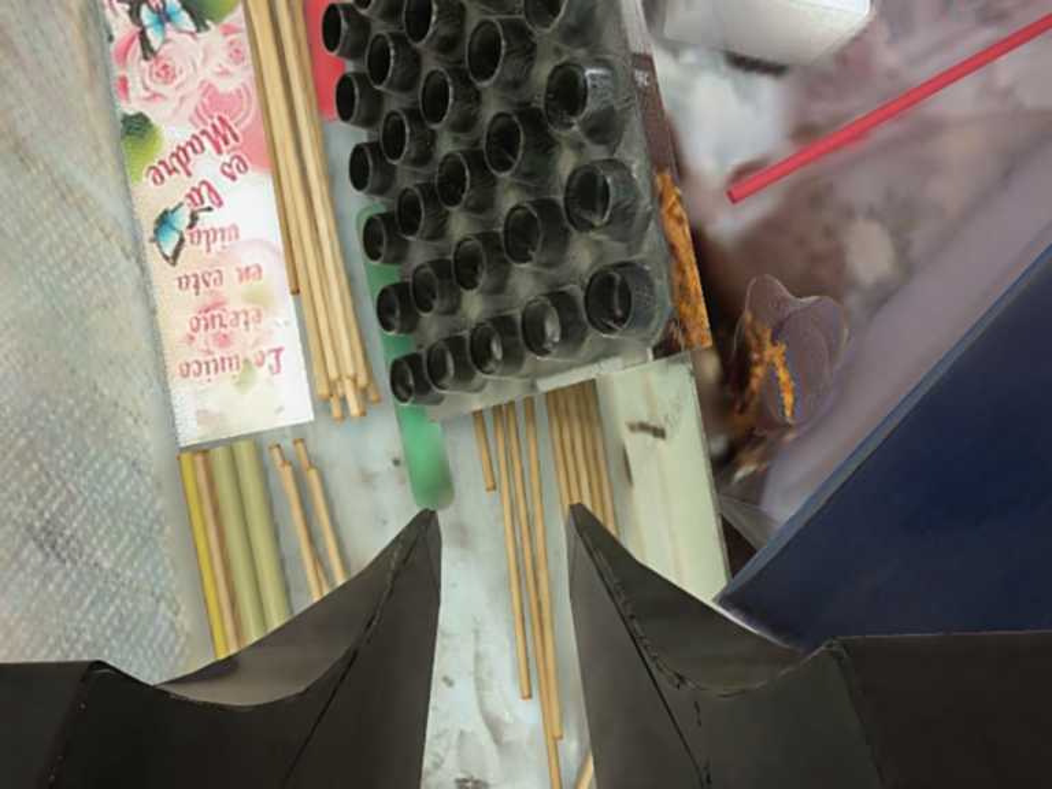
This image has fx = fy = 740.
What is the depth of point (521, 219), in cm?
17.4
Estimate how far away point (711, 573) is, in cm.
16.0
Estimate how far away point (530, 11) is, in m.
0.158
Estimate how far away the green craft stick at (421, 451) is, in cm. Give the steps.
Real span: about 1.3 cm
Edges: (404, 455), (444, 447)
Apparent span = sqrt((444 - 404)^2 + (455 - 447)^2) = 41 px
Distance = focal length * real span / apparent span = 740 * 1.3 / 41 = 23.5 cm
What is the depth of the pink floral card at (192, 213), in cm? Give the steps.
Real span: about 4.4 cm
Edges: (135, 224), (275, 199)
Apparent span = sqrt((275 - 135)^2 + (224 - 199)^2) = 142 px
Distance = focal length * real span / apparent span = 740 * 4.4 / 142 = 22.9 cm
